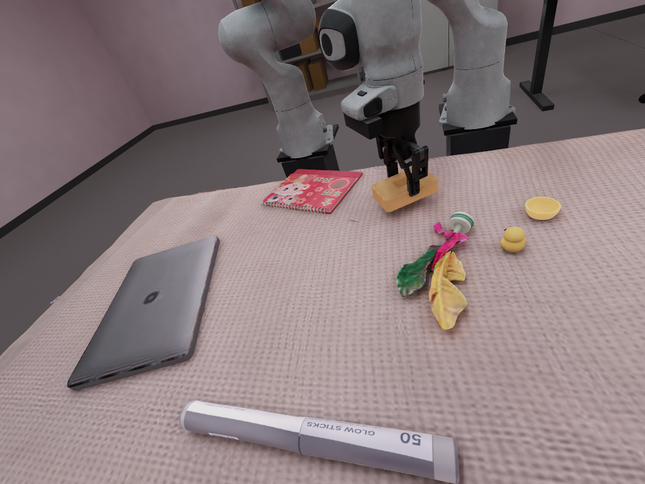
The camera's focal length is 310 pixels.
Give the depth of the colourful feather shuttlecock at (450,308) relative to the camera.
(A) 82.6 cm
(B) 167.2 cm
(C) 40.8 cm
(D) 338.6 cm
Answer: (C) 40.8 cm
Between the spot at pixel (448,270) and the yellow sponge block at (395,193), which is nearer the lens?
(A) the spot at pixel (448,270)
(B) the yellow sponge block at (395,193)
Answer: (A) the spot at pixel (448,270)
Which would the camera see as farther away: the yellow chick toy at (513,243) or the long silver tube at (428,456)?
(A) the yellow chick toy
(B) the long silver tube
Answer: (A) the yellow chick toy
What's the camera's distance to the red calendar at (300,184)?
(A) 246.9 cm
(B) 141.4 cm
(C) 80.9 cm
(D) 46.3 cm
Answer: (C) 80.9 cm
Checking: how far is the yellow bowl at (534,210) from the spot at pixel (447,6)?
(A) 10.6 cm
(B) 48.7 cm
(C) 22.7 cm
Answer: (B) 48.7 cm
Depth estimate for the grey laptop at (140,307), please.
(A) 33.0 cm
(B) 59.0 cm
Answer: (B) 59.0 cm
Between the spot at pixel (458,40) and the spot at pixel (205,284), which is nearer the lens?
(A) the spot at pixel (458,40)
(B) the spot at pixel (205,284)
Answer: (B) the spot at pixel (205,284)
